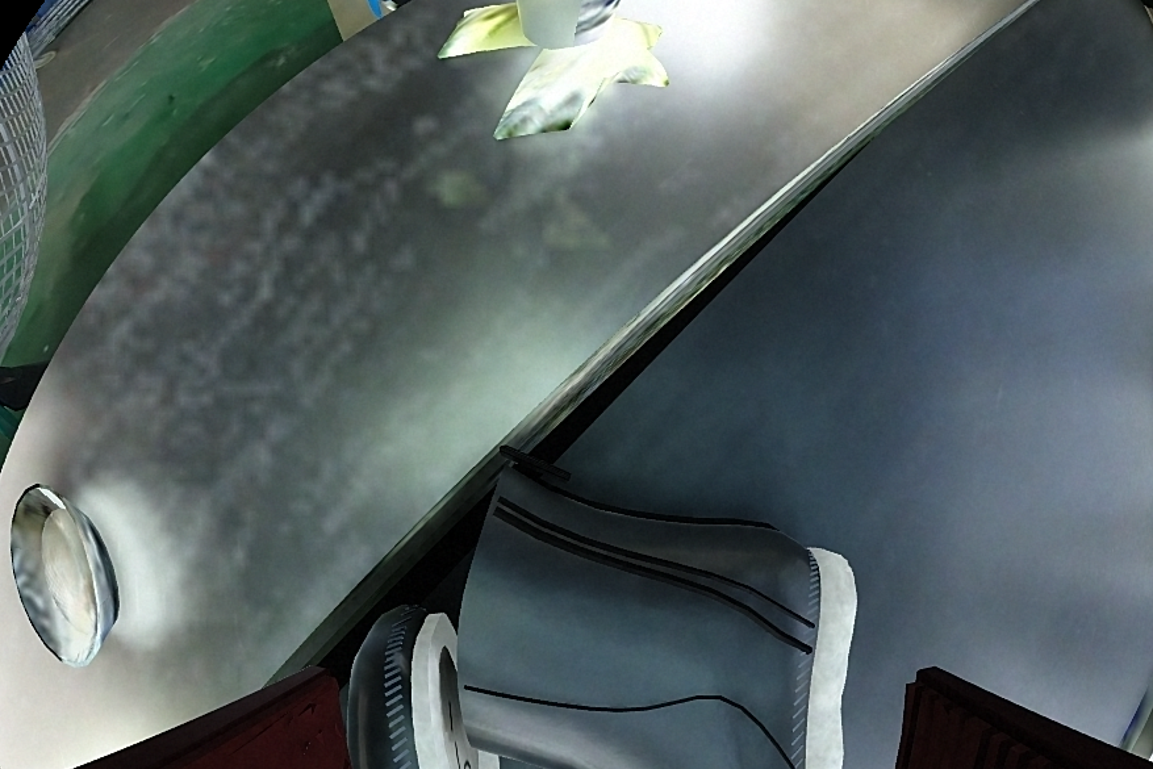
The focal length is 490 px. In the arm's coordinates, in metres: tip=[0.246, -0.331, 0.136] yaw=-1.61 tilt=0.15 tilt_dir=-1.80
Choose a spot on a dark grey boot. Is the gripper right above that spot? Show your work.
Dark grey boot: at (597, 635)
Going straight down, the gripper lands at: (584, 619)
Error right in the image ≈ 0.003 m
Error up in the image ≈ -0.005 m
Image right, in the arm's axes = (cos(yaw), sin(yaw)) = (cos(-1.61), sin(-1.61)) = (-0.039, -0.999)
Image up, in the arm's axes = (-sin(yaw), cos(yaw)) = (0.999, -0.039)
Move = error right · image right + error up · image up = 0.003 · (-0.039, -0.999) + (-0.005) · (0.999, -0.039) = (-0.005, -0.003) m
Target = tip + move = (0.246, -0.331) + (-0.005, -0.003) = (0.241, -0.334) m
Length of the move = √((-0.005)² + (-0.003)²) = 0.006 m
Lined up (within 0.02 m)? 0.006 < 0.02, so yes
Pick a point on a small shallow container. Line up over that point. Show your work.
Small shallow container: at (99, 609)
Going straight down, the gripper lands at: (584, 619)
Error right in the image ≈ -0.210 m
Error up in the image ≈ -0.021 m (as if seen from straight overhead; perspective puts the point's pixel above the landing spot)
Image right, in the arm's axes = (cos(yaw), sin(yaw)) = (cos(-1.61), sin(-1.61)) = (-0.039, -0.999)
Image up, in the arm's axes = (-sin(yaw), cos(yaw)) = (0.999, -0.039)
Move = error right · image right + error up · image up = -0.210 · (-0.039, -0.999) + (-0.021) · (0.999, -0.039) = (-0.013, 0.211) m
Target = tip + move = (0.246, -0.331) + (-0.013, 0.211) = (0.233, -0.120) m
Length of the move = √((-0.013)² + 0.211²) = 0.211 m
Lined up already (within 0.02 m)? 0.211 ≥ 0.02, so no
